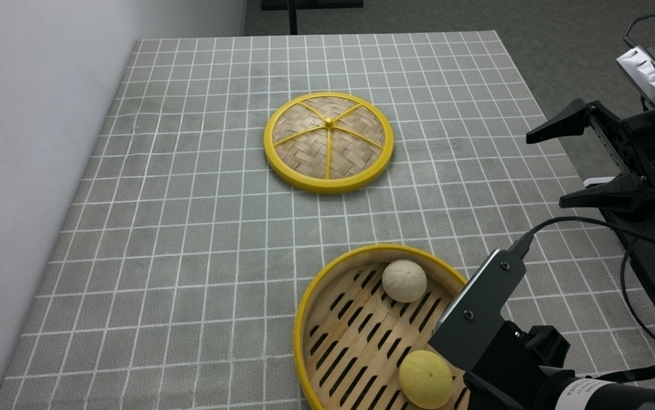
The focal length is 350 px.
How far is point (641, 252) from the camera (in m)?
0.495
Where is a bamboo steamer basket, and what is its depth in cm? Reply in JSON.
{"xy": [377, 361], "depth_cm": 39.3}
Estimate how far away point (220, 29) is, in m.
1.556
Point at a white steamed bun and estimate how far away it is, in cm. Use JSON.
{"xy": [404, 286], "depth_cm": 40.5}
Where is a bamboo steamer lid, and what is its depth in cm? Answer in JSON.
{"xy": [326, 145], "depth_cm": 55.5}
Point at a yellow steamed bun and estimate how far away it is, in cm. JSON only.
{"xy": [426, 386], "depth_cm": 34.7}
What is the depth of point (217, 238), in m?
0.502
